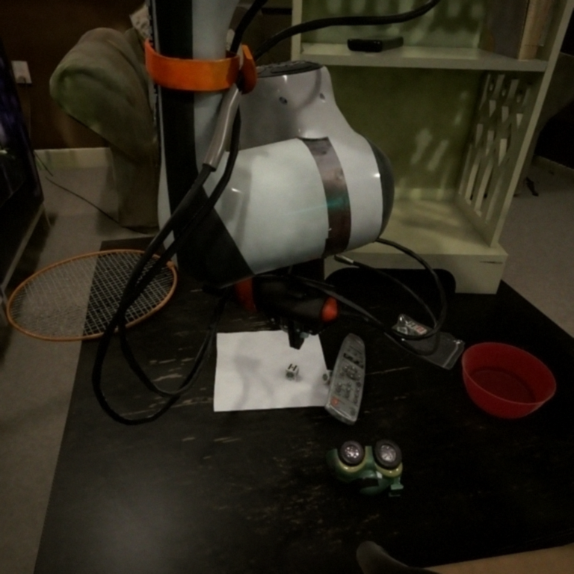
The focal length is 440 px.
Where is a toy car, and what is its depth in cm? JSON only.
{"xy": [385, 468], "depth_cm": 46.4}
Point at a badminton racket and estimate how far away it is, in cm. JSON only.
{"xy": [89, 336], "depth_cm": 69.6}
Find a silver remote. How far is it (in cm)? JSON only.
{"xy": [351, 389], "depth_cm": 59.7}
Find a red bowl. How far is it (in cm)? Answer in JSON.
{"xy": [493, 384], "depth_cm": 63.8}
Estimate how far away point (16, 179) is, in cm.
150.7
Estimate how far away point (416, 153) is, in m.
0.945
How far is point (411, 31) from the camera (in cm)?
81.9
